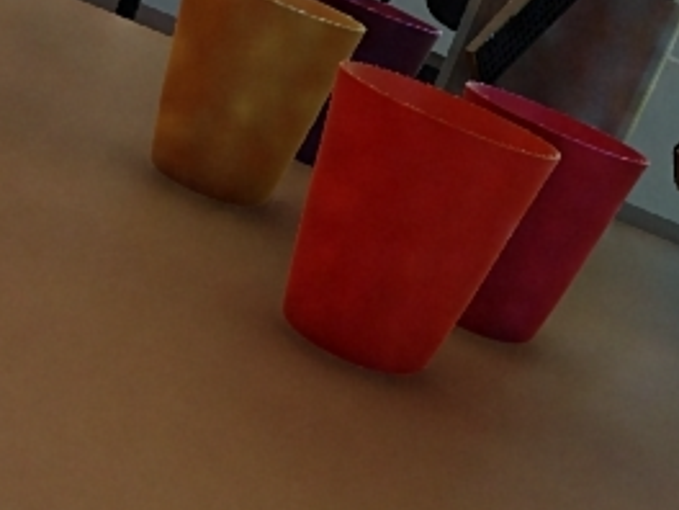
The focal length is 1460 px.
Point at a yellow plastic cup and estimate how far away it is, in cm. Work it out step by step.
Location: (227, 83)
Edge pixels: (167, 60), (315, 119)
Span in pixels = √((315 - 167)² + (119 - 60)²) = 159 px
Actual span ≈ 6.4 cm
Depth = focal length · actual span / span in pixels = 1460 · 6.4 / 159 = 58.8 cm
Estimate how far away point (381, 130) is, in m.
0.442
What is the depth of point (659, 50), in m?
1.040
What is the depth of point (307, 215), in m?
0.472
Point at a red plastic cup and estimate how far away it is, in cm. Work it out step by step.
Location: (392, 207)
Edge pixels: (308, 191), (492, 265)
Span in pixels = √((492 - 308)² + (265 - 191)²) = 198 px
Actual span ≈ 6.3 cm
Depth = focal length · actual span / span in pixels = 1460 · 6.3 / 198 = 46.5 cm
